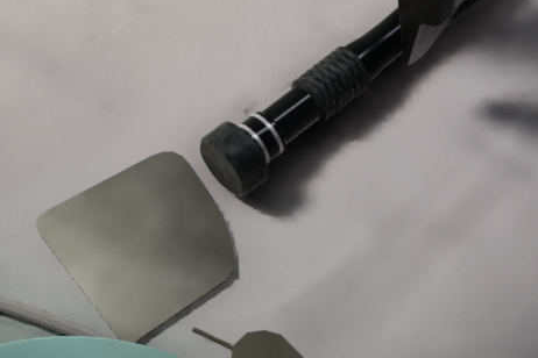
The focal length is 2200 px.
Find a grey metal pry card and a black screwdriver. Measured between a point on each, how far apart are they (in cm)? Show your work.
Grey metal pry card: at (137, 265), depth ≈ 51.7 cm
Black screwdriver: at (330, 92), depth ≈ 53.0 cm
Gap across the image ≈ 6.1 cm
Depth gap = 53.0 - 51.7 = 1.3 cm
Straight-line distance = sqrt(gap across the image^2 + depth gap^2) = sqrt(6.1^2 + 1.3^2) = 6.2 cm
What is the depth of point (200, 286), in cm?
51.5
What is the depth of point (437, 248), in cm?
52.3
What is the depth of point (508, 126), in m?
0.540
